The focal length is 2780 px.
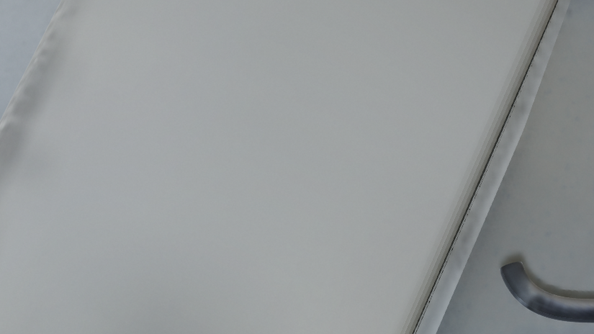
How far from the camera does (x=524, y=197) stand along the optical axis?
1.48 meters

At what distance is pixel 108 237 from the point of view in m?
1.05

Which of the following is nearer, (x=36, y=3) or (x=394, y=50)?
(x=394, y=50)

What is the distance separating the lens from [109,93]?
3.527 feet

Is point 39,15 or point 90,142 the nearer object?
point 90,142

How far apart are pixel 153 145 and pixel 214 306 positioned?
2.71 inches

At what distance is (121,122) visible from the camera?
1.07 meters

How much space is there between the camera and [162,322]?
1044 millimetres

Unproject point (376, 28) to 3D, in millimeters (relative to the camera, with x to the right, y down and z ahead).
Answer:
(31, -54, 1090)

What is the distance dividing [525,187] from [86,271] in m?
0.48

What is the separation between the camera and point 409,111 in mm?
1079

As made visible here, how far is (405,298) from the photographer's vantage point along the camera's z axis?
1.05 meters

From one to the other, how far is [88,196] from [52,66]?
0.06m

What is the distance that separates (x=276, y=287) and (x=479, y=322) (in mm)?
422

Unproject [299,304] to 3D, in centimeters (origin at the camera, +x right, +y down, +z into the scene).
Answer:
(0.1, 5.2, 105.0)

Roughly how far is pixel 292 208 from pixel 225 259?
0.03 metres

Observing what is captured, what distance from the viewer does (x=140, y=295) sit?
3.437 feet

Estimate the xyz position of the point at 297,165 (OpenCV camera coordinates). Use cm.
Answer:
(0.0, -0.1, 106.9)

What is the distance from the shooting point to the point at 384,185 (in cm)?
106.8

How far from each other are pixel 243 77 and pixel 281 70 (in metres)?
0.01

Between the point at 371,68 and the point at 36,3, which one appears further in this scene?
the point at 36,3
